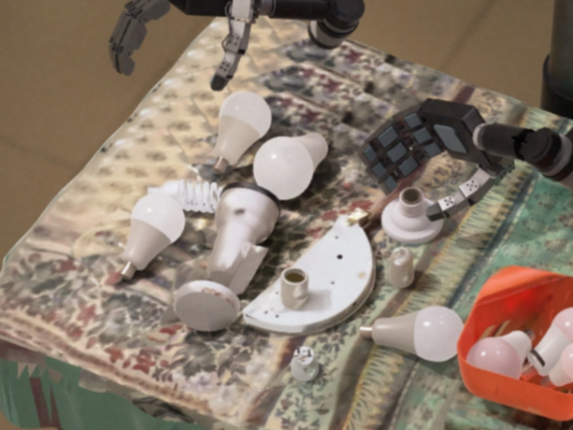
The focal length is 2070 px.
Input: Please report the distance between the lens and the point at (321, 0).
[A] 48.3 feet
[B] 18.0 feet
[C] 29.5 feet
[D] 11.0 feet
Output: [D]
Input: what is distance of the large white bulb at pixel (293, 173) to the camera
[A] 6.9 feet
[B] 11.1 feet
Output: [B]
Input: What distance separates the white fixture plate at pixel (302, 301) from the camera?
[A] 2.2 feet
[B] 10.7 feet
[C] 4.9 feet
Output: [B]
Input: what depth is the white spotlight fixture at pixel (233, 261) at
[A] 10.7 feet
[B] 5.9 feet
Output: [A]
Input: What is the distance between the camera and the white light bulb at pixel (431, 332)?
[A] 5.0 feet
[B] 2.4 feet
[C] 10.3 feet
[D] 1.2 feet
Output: [C]
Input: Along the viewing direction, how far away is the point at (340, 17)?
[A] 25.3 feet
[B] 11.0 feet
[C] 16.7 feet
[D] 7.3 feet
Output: [B]
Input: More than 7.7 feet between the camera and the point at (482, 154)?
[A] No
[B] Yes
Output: [B]
